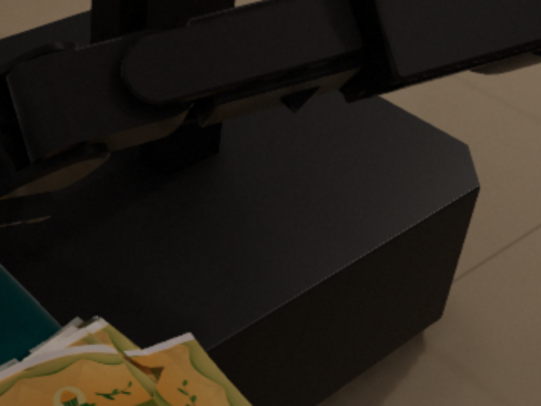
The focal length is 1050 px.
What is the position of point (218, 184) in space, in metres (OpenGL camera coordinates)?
(-0.059, 0.021, -1.184)

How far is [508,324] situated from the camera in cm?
142.3

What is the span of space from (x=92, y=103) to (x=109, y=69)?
0.077 feet

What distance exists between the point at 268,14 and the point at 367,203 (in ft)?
1.867

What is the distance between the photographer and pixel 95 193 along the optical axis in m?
1.143

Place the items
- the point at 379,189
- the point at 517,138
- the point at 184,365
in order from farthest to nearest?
the point at 517,138, the point at 379,189, the point at 184,365

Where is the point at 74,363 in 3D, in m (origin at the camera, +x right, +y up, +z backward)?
(-0.141, -0.116, -0.747)

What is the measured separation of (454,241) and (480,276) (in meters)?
0.246

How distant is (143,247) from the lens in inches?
42.52

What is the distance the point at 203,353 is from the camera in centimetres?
81.3

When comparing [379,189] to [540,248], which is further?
[540,248]

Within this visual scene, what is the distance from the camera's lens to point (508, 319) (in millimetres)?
1431

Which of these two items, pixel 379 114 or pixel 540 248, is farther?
pixel 540 248

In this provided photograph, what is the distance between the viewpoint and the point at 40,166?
632 millimetres

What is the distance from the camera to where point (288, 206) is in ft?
3.830

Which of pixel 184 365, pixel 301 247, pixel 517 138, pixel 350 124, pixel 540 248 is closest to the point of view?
pixel 184 365

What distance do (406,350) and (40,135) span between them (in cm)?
83.4

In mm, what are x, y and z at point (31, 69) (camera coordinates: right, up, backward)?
(-143, 80, -620)

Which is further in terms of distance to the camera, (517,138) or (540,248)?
(517,138)

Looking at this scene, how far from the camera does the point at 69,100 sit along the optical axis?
619mm

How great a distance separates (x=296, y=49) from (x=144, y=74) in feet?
0.310

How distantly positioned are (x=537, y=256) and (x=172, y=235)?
26.02 inches

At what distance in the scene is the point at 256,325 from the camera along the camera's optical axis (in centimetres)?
101.5
